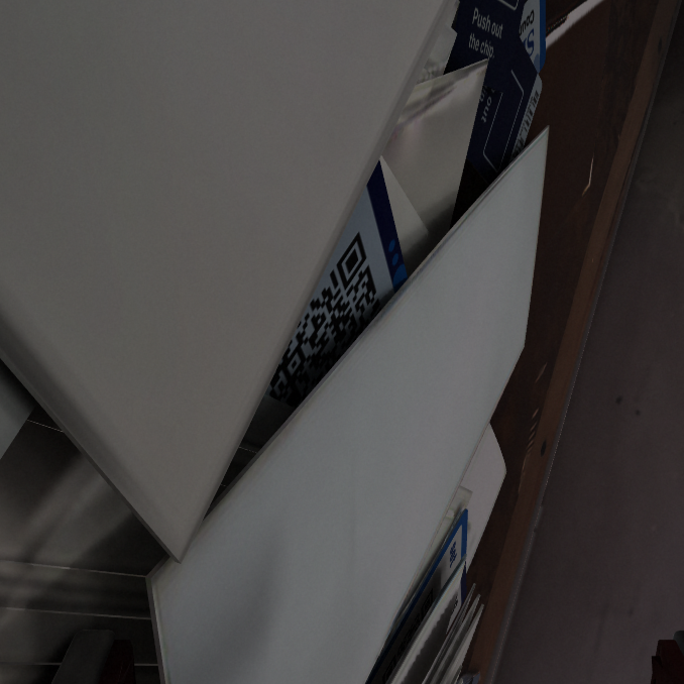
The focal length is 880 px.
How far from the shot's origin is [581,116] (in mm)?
381

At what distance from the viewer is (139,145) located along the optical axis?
8.5 centimetres

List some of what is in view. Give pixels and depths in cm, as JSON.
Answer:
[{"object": "single white card", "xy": [318, 582], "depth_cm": 15.8}]

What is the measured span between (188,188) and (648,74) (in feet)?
1.46

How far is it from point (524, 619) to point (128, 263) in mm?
424

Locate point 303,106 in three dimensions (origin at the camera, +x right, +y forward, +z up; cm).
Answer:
(-0.5, 11.3, 3.0)

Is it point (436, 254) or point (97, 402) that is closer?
point (97, 402)

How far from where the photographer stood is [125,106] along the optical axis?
3.23 inches

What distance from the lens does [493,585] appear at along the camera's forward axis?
42.2cm

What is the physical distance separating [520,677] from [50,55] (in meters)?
0.45

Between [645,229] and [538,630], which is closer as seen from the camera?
[538,630]

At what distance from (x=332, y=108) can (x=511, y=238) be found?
177 mm

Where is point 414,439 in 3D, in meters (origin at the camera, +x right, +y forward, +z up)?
(0.017, 0.207, -0.023)

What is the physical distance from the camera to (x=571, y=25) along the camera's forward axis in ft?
1.12

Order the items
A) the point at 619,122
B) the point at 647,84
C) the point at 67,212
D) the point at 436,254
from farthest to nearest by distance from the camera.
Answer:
the point at 647,84, the point at 619,122, the point at 436,254, the point at 67,212

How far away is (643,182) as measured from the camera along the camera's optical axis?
49.7 centimetres

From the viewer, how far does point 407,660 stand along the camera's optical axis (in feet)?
0.85

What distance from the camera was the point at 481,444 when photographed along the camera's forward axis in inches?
12.32
